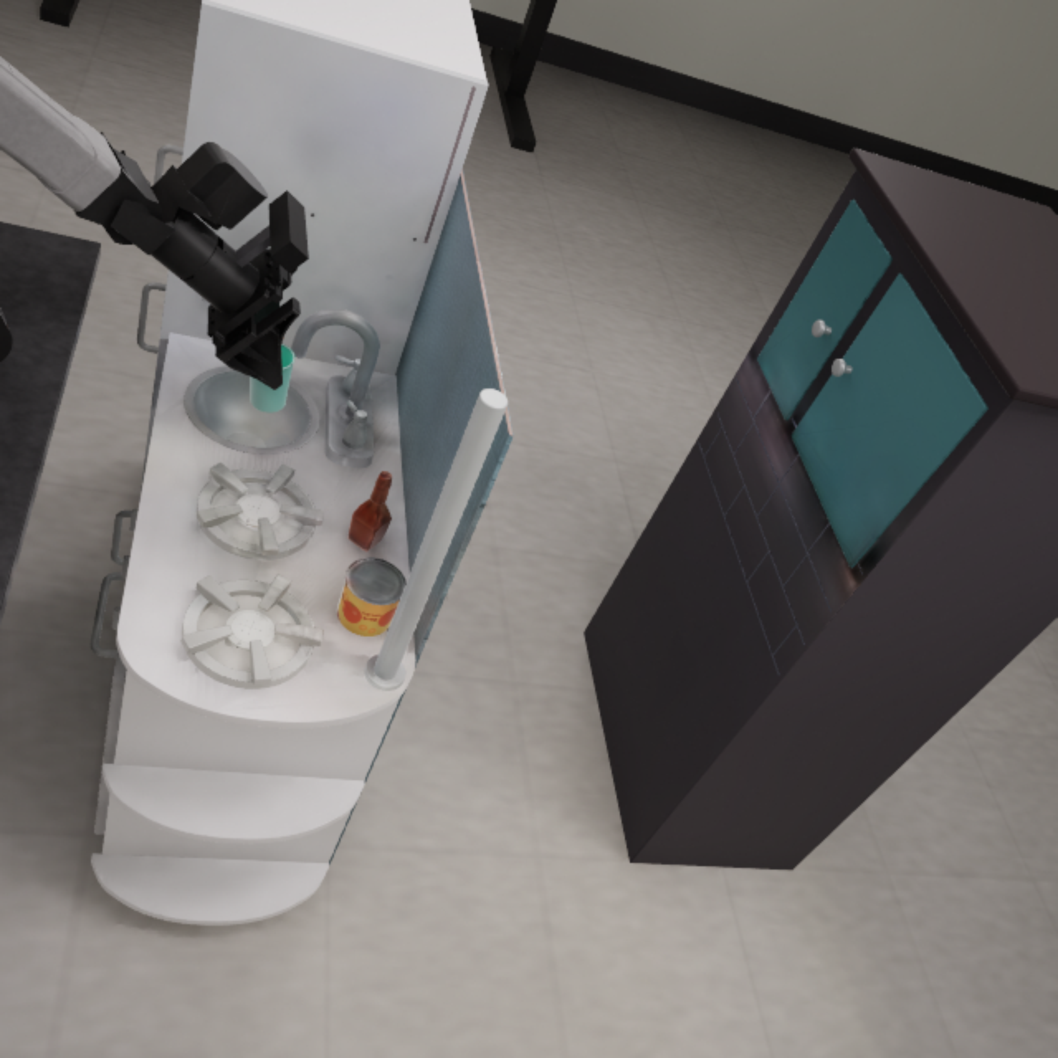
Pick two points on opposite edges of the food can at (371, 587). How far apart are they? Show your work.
Real span: about 8.2 cm
Opposite edges: (354, 632), (383, 558)
Span in the image = sqrt((383 - 354)^2 + (632 - 558)^2) = 79 px
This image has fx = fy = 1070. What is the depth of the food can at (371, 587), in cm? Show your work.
Distance = focal length * real span / span in the image = 1070 * 8.2 / 79 = 111.1 cm
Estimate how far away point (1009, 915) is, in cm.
179.7
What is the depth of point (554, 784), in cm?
167.3
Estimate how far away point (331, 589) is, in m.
1.15
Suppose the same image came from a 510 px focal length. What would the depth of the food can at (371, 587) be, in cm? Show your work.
Distance = focal length * real span / span in the image = 510 * 8.2 / 79 = 52.9 cm
